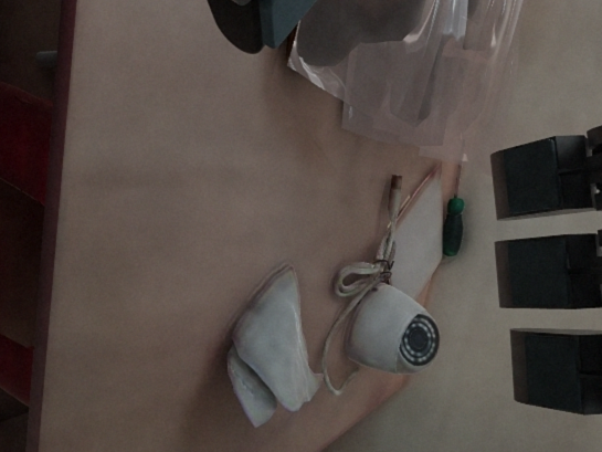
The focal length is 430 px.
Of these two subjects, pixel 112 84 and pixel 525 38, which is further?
pixel 525 38

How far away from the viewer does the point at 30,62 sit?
2.284 feet

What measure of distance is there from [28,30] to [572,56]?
2.512 ft

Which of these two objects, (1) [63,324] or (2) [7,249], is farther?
(2) [7,249]

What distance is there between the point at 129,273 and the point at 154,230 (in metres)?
0.03

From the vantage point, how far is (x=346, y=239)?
39.0 centimetres

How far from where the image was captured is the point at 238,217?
0.27 m

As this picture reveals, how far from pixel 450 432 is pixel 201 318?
512mm

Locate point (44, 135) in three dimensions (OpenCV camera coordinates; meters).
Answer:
(-0.276, -0.097, 0.477)

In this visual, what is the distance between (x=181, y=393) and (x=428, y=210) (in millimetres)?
352

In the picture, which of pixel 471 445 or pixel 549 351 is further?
pixel 471 445

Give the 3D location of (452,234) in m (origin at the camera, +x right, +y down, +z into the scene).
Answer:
(0.205, 0.012, 0.586)

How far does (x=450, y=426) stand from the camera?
0.62 m

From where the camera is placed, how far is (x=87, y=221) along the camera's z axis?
0.646 ft

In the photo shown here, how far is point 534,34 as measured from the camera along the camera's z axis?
1.804ft

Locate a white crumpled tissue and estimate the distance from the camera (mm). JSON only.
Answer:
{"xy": [266, 345], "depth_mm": 281}

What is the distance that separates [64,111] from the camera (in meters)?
0.18

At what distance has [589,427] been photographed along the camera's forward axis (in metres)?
0.52
